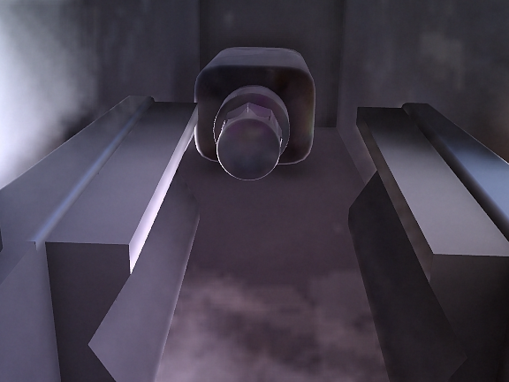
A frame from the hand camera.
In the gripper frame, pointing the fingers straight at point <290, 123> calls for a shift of 0.2 inches to the right and 0.8 inches down.
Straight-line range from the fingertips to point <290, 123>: 4.2 inches.
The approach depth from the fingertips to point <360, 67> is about 5.2 inches.
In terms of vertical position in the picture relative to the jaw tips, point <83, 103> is further up.
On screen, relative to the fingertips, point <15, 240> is lower.
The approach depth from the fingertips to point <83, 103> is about 0.3 inches.
